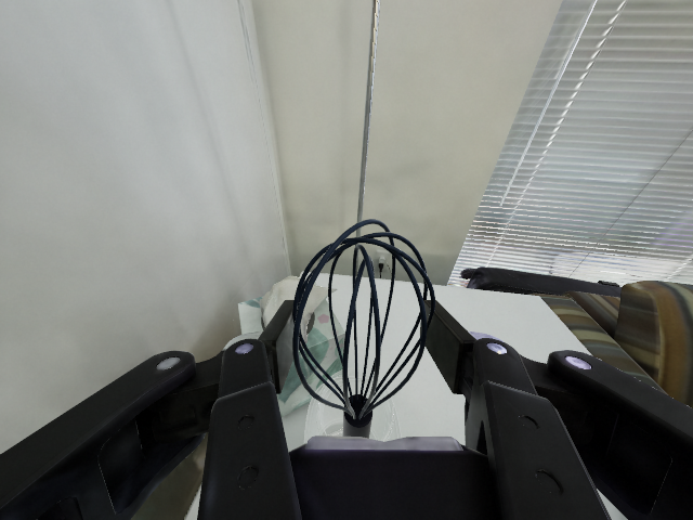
- Which lies at the greater depth: the dark whisk at <356, 405> or the spot at pixel <89, 308>?
- The spot at pixel <89, 308>
- is the camera less than 90cm away from the spot at pixel <484, 66>
Write 1 for yes and 0 for no.
- 1
- Which of the spot at pixel <533, 374> or the spot at pixel <181, 254> is the shorter distance from the camera?
- The spot at pixel <533, 374>
- How much distance separates the camera from the spot at pixel <65, 111>?
- 25.3cm
- Need depth of the spot at pixel <296, 465> from the camera.
- 3.7cm
